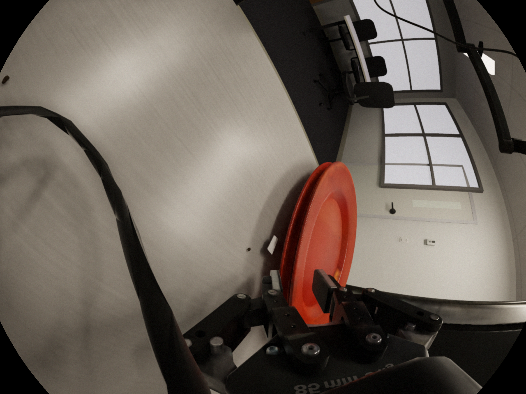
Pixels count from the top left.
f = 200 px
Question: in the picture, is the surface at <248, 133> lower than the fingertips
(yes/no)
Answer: No.

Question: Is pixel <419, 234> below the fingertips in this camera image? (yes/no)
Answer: No.

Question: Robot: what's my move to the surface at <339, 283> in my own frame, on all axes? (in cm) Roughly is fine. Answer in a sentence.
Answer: That's 11 centimetres right, 9 centimetres down and 16 centimetres forward.

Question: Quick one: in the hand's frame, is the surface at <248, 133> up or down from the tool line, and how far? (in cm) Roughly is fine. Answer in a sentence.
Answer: The TCP, moving up or down in gripper coordinates to center on the surface at <248, 133>, needs to go 12 centimetres up.

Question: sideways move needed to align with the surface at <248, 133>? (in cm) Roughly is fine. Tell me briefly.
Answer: About 4 centimetres left.

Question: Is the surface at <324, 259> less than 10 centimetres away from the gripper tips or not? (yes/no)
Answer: no

